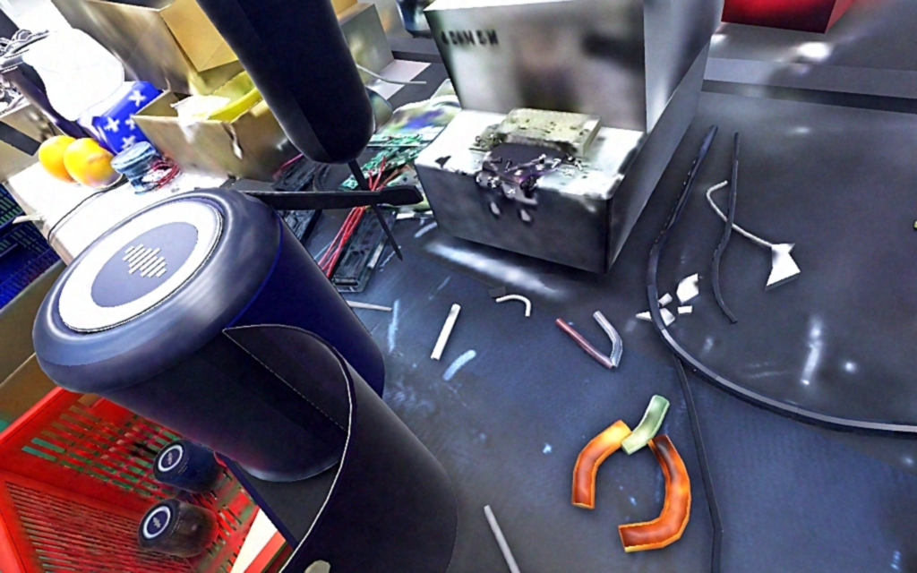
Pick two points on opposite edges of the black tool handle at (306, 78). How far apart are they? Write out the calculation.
Actual span ≈ 3.6 cm
Opposite edges: (267, 105), (349, 50)
Span in pixels = √((349 − 267)² + (105 − 50)²) = 99 px
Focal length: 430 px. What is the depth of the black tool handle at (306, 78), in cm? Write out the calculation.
Depth = focal length × actual span / span in pixels = 430 × 3.6 / 99 = 15.6 cm
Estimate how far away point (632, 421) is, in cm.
24.1
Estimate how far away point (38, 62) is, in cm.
52.6
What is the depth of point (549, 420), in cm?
25.2
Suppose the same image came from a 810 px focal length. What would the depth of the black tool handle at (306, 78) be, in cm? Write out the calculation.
Depth = focal length × actual span / span in pixels = 810 × 3.6 / 99 = 29.5 cm
